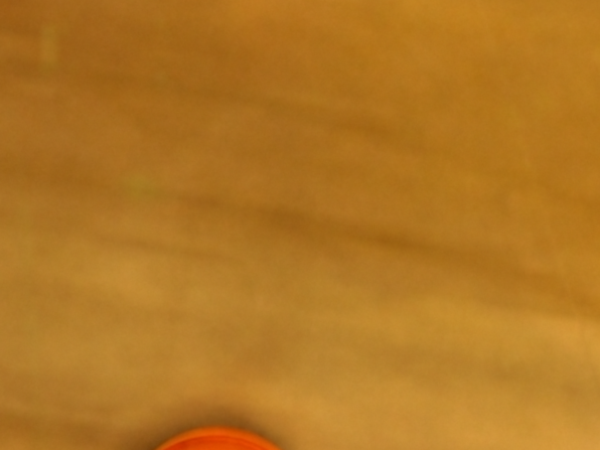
What's the distance to the spot at [274, 438] from the camera position in cm?
Around 18.9 cm.
What depth would a depth sensor at the camera report for the spot at [381, 232] in cm?
Around 19.0 cm.
does the spot at [10, 377] exceed 43 cm in distance from the camera
Reply YES or NO.
NO.
Determine the distance from the spot at [10, 377] to the spot at [187, 329]. Report lengths in cm.
Around 3.6 cm.
Tell me if the spot at [13, 143] is nearer to the camera than 40 cm. Reply YES or NO.
YES.
Camera-to-spot at [404, 396] range in cm?
Around 19.0 cm.
